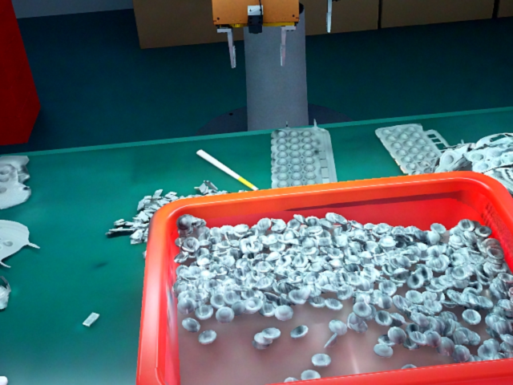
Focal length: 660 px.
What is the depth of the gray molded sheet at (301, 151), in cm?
119.2
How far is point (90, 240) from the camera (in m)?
1.016
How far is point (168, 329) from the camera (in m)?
0.717
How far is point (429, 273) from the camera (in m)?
0.770
